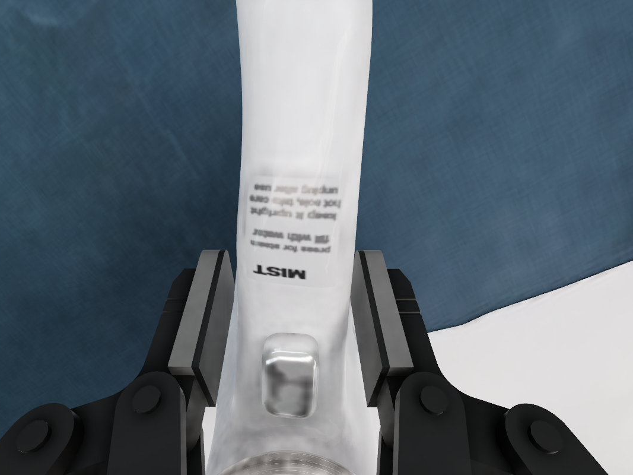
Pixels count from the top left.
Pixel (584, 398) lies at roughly 0.26m from the camera.
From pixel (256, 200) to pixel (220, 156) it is 0.14m.
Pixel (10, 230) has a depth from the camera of 0.21m.
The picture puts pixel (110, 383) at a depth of 0.25m.
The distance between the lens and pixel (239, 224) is 0.08m.
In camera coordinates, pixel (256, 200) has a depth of 0.07m.
